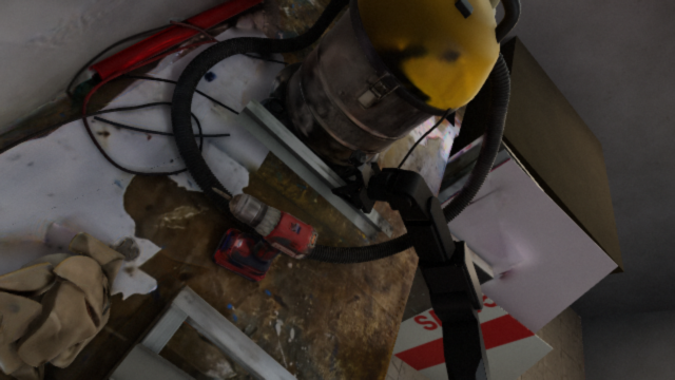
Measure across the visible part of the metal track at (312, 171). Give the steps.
True size ≈ 45.6 cm
Opposite edges: (243, 108), (378, 232)
Size in pixels = √((378 − 243)² + (232 − 108)²) = 183 px
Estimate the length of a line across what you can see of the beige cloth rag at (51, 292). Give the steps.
True size ≈ 14.9 cm
Opposite edges: (33, 259), (82, 348)
Size in pixels = √((82 − 33)² + (348 − 259)²) = 102 px
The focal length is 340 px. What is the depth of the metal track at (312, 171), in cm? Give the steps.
Distance from the camera = focal length × true size ÷ size in pixels = 340 × 45.6 ÷ 183 = 84.7 cm
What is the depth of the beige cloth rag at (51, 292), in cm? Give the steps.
Distance from the camera = focal length × true size ÷ size in pixels = 340 × 14.9 ÷ 102 = 49.7 cm
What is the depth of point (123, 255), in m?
0.59
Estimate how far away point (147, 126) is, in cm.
72.2
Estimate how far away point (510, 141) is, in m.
1.50
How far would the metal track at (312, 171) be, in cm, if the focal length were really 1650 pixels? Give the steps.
Distance from the camera = focal length × true size ÷ size in pixels = 1650 × 45.6 ÷ 183 = 411.1 cm
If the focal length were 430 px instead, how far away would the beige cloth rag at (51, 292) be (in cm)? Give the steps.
Distance from the camera = focal length × true size ÷ size in pixels = 430 × 14.9 ÷ 102 = 62.8 cm
